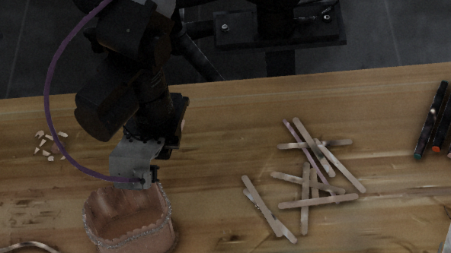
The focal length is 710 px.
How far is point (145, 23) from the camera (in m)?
0.826
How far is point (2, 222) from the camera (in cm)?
105.5
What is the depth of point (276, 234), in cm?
98.8
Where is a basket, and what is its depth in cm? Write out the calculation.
Location: (132, 248)
Opposite edges: (90, 239), (170, 206)
Apparent size = √((170 − 90)² + (239 − 206)²) = 87 px
Actual size ≈ 11.2 cm
Distance = focal length × actual size / apparent size = 710 × 11.2 / 87 = 91.4 cm
